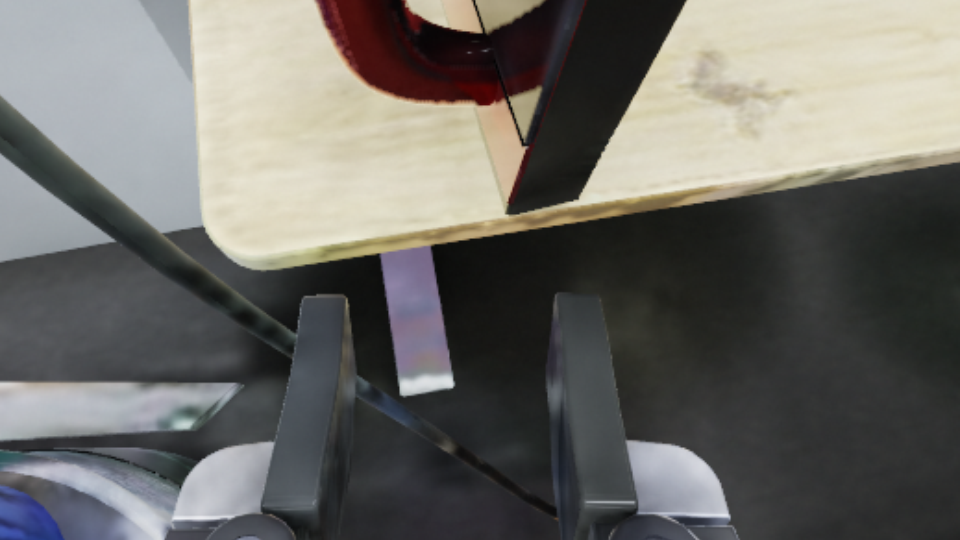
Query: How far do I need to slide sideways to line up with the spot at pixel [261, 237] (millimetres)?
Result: Left 65 millimetres
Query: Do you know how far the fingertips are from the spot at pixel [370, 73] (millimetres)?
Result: Around 66 millimetres
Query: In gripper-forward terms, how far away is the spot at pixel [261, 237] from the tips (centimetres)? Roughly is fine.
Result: Around 11 centimetres
